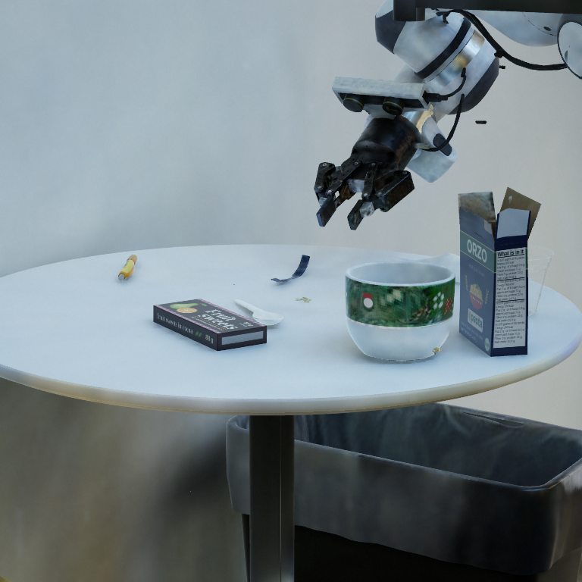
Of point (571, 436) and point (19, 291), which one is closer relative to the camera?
point (19, 291)

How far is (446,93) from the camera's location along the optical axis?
7.797ft

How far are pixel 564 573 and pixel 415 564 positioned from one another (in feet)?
0.757

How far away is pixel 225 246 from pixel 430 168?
0.311m

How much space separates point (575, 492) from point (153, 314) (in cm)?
76.5

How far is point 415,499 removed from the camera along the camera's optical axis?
8.248ft

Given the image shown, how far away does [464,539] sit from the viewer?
8.171 feet

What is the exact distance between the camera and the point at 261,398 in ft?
5.825

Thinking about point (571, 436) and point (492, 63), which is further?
point (571, 436)

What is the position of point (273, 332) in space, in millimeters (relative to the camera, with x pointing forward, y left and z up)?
(2030, 20, -47)

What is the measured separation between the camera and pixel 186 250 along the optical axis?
97.02 inches

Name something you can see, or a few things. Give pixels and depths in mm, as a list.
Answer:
- open dark blue box (489, 247): 1914 mm
- dark candy pack (176, 317): 2022 mm
- white spoon (264, 317): 2079 mm

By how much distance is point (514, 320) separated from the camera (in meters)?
1.926

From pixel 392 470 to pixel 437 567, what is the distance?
0.512 feet

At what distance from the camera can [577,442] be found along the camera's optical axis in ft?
8.765

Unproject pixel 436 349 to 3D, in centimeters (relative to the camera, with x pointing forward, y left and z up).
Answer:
(191.1, -15.7, -6.3)

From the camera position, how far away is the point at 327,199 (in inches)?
91.32
